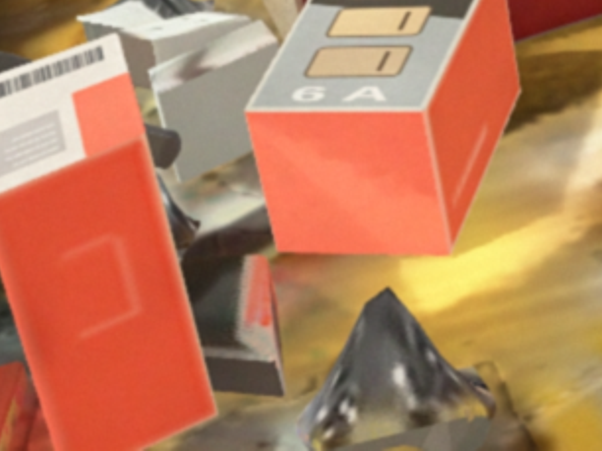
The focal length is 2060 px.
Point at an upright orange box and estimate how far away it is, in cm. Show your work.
Position in the image: (140, 353)
Opposite edges: (2, 276), (170, 230)
Apparent size = sqrt((170 - 2)^2 + (276 - 230)^2) = 174 px
Real size: about 4.4 cm
Distance from the camera = focal length * real size / apparent size = 2060 * 4.4 / 174 = 52.1 cm
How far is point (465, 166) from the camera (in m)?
0.600
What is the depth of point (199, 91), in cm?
63.6
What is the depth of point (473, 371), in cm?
53.4
